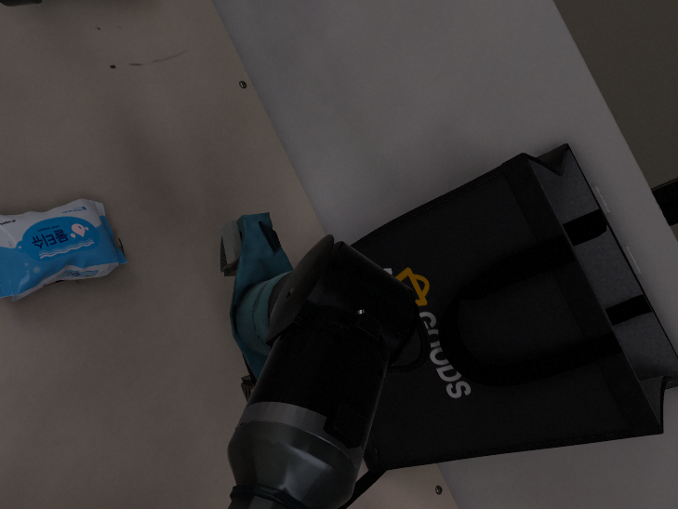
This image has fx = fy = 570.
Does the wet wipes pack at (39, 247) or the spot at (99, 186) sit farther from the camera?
the spot at (99, 186)
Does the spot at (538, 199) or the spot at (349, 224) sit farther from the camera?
the spot at (349, 224)
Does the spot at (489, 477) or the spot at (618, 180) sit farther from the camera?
the spot at (489, 477)
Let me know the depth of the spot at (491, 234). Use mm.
578 mm
